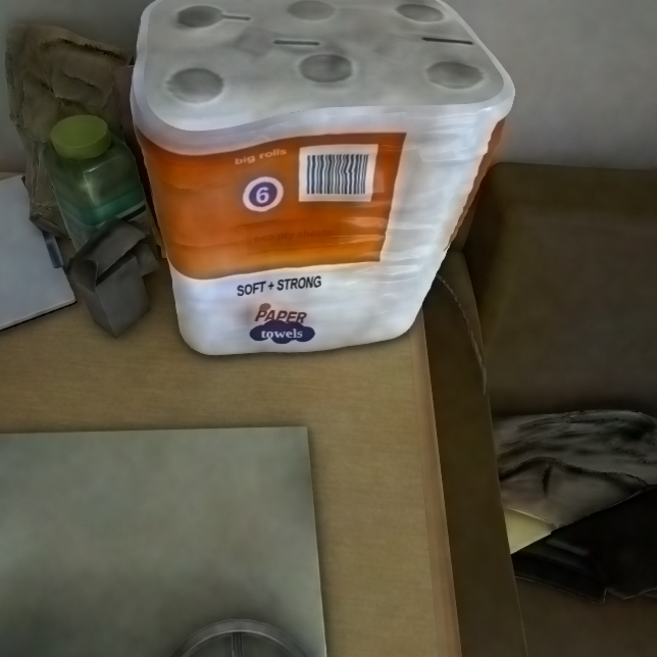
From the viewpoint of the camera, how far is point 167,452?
475 mm

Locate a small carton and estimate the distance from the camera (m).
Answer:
(125, 300), 0.559 m

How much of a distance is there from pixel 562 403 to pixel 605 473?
13.4 cm

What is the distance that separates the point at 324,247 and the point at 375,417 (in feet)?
0.68

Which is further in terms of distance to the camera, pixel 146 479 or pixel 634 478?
pixel 634 478

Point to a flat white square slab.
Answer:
(11, 268)

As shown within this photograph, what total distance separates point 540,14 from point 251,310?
1.551 feet

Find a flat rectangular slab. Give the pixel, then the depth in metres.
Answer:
[30,574], 0.383 metres

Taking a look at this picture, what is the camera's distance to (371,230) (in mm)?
477

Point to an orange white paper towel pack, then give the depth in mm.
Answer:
(247, 148), 383 mm

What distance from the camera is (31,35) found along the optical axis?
22.38 inches

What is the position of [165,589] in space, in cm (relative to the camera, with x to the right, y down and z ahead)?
(-14.9, 23.9, 39.5)

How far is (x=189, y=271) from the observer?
0.46 metres

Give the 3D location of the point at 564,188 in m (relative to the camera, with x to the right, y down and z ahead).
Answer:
(0.315, -0.185, 0.743)

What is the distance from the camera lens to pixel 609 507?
2.488 ft

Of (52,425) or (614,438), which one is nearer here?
(52,425)

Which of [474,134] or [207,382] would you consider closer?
[474,134]

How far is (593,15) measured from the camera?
0.64 m

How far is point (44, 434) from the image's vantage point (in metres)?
0.47

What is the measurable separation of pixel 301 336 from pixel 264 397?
0.09 meters

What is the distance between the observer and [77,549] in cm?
40.3
